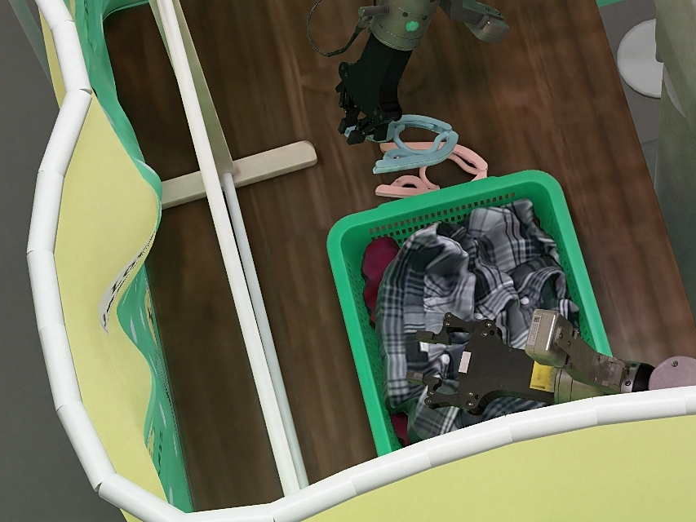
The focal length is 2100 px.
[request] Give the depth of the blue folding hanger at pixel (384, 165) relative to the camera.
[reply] around 2.26 m
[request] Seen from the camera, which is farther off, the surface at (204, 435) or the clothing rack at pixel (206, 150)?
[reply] the surface at (204, 435)
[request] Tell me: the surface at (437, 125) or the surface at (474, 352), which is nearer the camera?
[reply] the surface at (474, 352)
